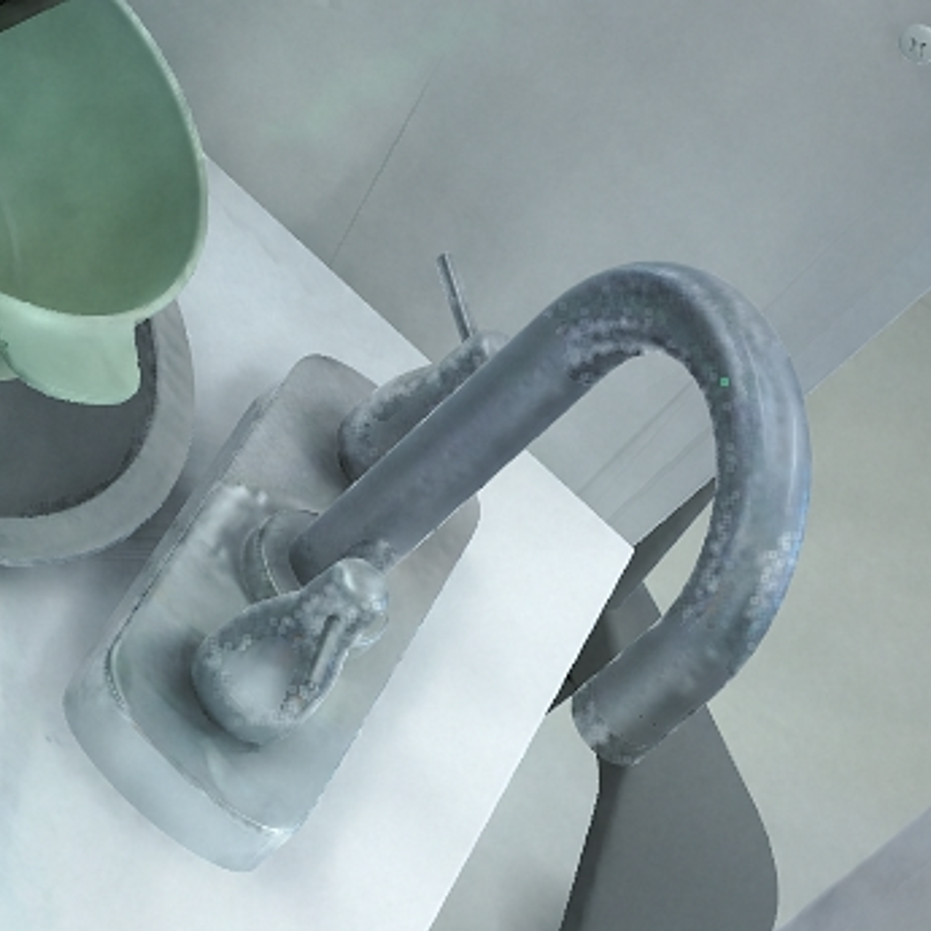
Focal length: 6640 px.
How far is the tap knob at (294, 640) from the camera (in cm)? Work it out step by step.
True size ~ 5.1 cm
Opposite edges: (212, 723), (370, 564)
Apparent size = sqrt((370 - 212)**2 + (723 - 564)**2) = 224 px
Distance = focal length * true size / apparent size = 6640 * 5.1 / 224 = 151.2 cm
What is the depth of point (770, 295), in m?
1.544
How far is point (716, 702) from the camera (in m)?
3.093
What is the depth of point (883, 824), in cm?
312.3
